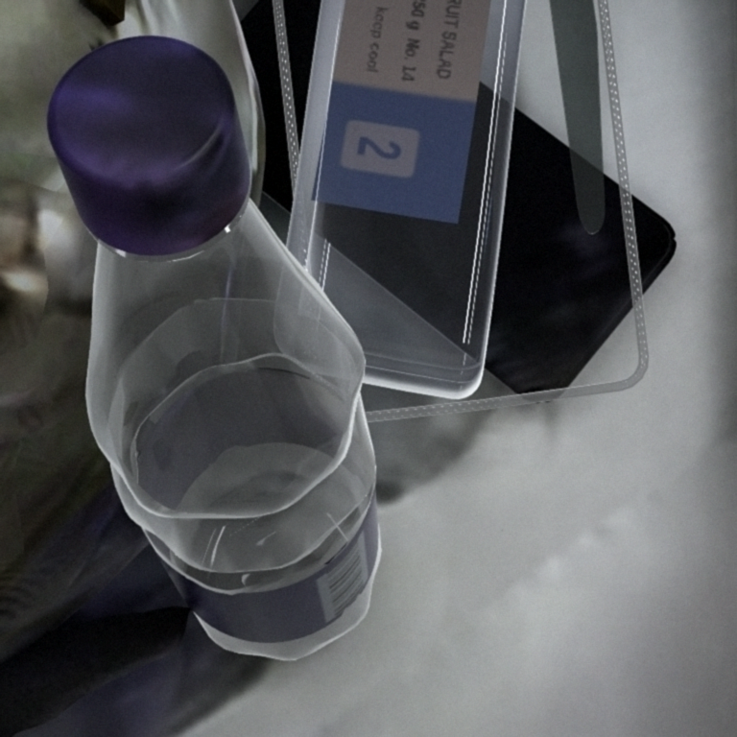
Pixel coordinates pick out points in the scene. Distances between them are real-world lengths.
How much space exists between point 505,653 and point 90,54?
10.09 inches

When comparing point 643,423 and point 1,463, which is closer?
point 1,463

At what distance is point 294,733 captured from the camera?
38.8 centimetres

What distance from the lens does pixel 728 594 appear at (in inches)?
15.33

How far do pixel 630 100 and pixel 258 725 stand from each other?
0.795 ft

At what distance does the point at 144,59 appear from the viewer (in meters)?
0.192

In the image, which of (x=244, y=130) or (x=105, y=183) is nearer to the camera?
(x=105, y=183)

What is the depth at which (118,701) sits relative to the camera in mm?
399

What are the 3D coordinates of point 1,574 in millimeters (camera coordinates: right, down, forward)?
(-91, 51, 308)

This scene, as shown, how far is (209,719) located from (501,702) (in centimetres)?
9.2

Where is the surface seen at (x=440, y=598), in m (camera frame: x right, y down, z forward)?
(0.023, 0.074, 0.400)

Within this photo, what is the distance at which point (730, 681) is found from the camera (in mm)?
379

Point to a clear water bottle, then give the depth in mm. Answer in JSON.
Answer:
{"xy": [257, 402], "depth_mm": 238}

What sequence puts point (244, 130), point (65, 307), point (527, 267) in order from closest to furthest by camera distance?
point (65, 307), point (244, 130), point (527, 267)

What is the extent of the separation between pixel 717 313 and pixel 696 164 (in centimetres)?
5.2

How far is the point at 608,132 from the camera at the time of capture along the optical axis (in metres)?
0.428

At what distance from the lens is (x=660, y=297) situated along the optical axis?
1.370 feet

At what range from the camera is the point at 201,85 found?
7.45 inches
